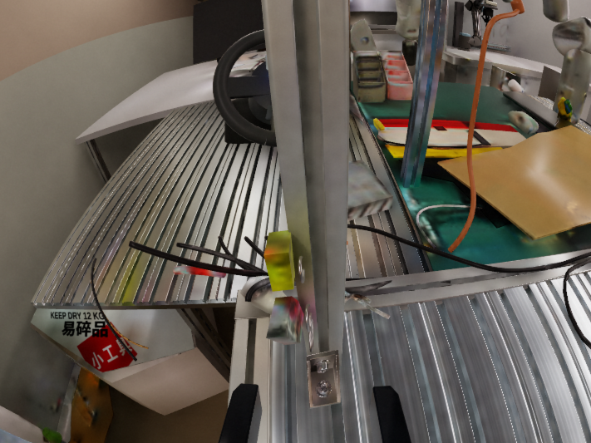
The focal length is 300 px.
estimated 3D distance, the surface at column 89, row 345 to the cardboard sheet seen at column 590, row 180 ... 1.401 m
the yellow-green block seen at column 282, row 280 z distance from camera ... 0.153 m
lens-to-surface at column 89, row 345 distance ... 0.754 m
